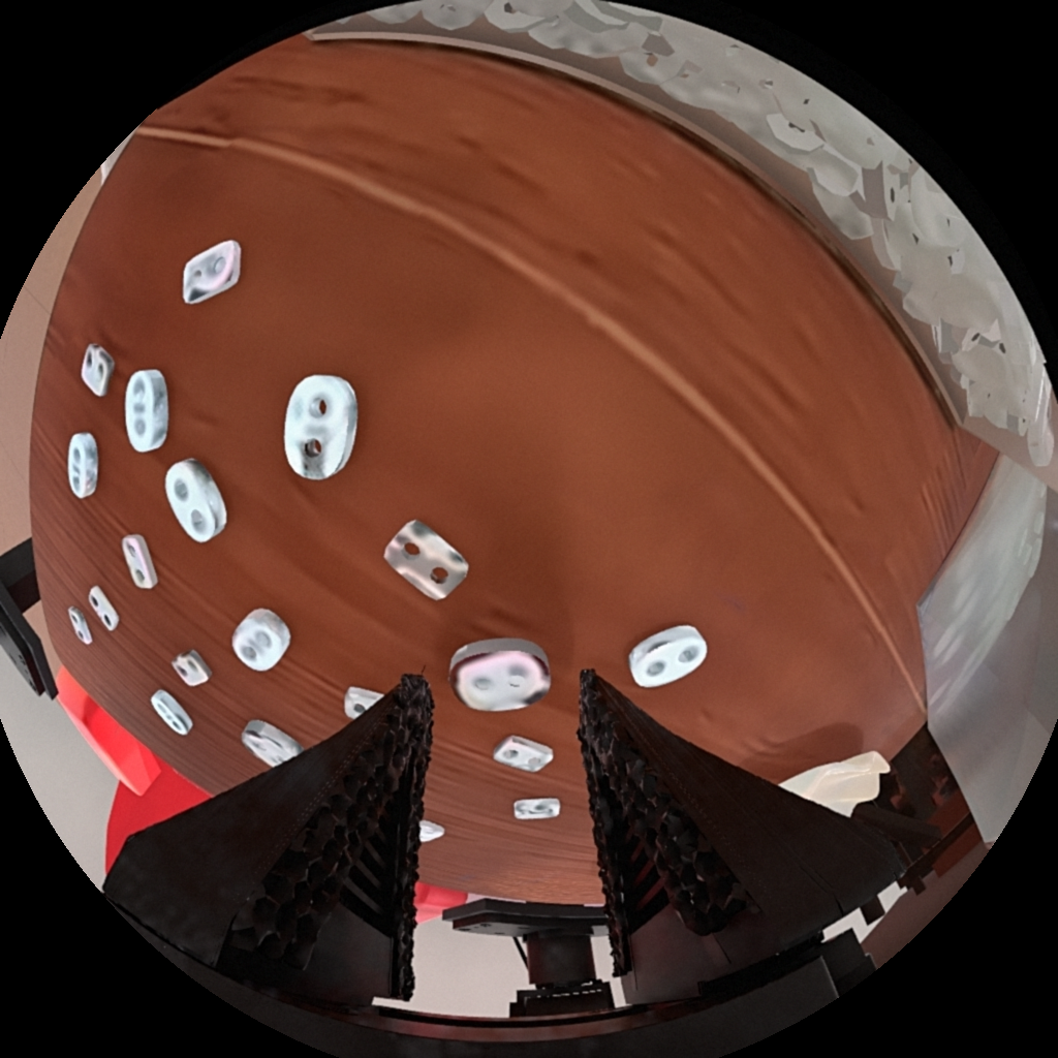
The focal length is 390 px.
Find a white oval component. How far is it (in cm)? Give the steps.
Position in the image: (486, 676)
Endpoints: (449, 674), (549, 674)
Size in the image = 549 − 449 = 100 px
Real size ≈ 2.6 cm
Depth = focal length × real size / size in the image = 390 × 2.6 / 100 = 10.1 cm
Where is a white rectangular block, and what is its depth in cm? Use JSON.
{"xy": [522, 749], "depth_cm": 11.0}
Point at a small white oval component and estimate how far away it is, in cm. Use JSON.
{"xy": [257, 652], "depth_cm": 8.9}
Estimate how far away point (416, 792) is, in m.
0.069
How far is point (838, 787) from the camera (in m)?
0.153
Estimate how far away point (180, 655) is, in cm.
9.3
